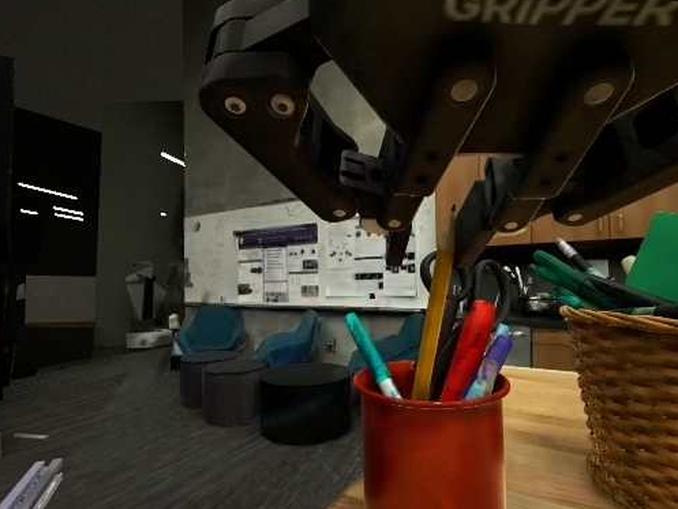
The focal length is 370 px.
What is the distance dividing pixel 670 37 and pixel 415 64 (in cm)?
4.5

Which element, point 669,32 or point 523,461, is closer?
point 669,32

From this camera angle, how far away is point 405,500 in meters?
0.17

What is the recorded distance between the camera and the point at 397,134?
0.308 feet

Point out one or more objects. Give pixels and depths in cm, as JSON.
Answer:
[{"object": "teal pen", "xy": [385, 386], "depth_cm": 22.5}, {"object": "yellow pencil", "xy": [423, 362], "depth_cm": 17.5}]

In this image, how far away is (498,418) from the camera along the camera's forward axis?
18.5cm

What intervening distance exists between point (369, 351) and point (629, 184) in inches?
6.74

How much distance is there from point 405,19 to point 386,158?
49mm

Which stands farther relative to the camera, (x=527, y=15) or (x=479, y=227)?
(x=479, y=227)

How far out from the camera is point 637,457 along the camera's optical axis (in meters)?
0.20

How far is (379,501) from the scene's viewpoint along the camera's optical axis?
0.611 feet

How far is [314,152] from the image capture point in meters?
0.10

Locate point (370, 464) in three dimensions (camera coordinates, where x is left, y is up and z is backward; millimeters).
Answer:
(-17, -114, -194)

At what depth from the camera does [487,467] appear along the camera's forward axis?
17.6cm

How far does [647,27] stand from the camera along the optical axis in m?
0.07

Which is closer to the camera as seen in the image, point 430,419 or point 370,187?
point 370,187

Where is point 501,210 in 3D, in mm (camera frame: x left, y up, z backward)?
(-51, 13, -115)

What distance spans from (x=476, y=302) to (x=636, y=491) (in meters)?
0.14
